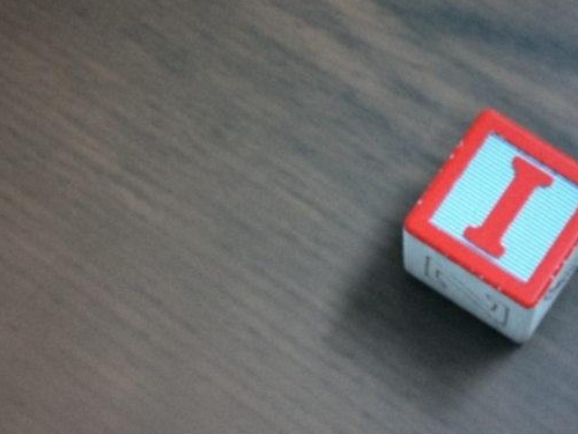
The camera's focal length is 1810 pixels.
### What distance is the spot at (377, 85) from the camera at, in centimetres? Roughly is fine. Just the number.
39

### Tell me the distance between the spot at (108, 233) and the block near (508, 196). Report lengths in centimetres. Roughly is fine. Just the number.
9

### Could you estimate how far the block near (508, 196) is from the camera, in centimetres? Roughly is fine. Just the number.
35

